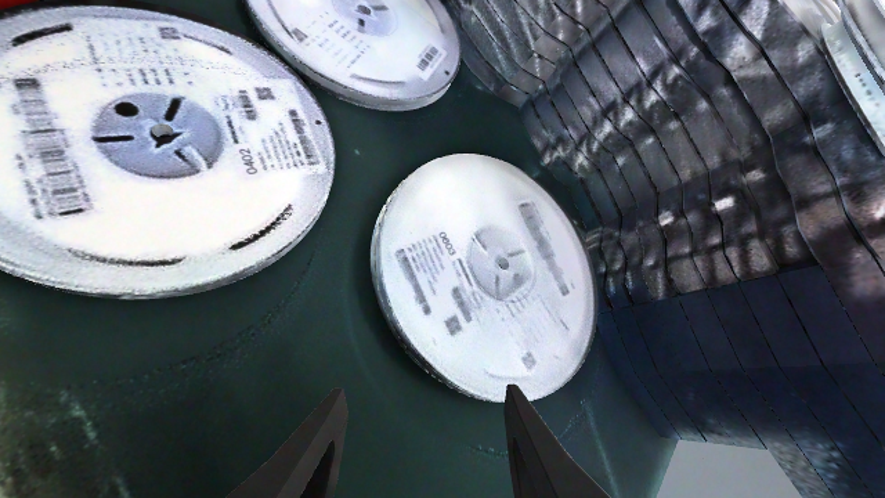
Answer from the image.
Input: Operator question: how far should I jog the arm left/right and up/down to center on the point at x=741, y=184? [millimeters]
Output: 190 millimeters right and 34 millimeters up
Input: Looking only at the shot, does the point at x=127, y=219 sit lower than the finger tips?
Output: No
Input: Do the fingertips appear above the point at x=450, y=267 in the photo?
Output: No
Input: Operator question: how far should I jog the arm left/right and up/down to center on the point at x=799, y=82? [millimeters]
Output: 203 millimeters right and 90 millimeters up
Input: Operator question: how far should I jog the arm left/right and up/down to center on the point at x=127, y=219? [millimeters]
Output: 143 millimeters left and 35 millimeters up
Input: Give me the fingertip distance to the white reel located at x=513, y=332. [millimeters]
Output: About 118 millimeters
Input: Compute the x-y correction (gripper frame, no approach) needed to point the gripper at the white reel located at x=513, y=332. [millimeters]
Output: 52 millimeters right and 54 millimeters down
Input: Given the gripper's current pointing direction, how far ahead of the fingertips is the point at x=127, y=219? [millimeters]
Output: About 72 millimeters
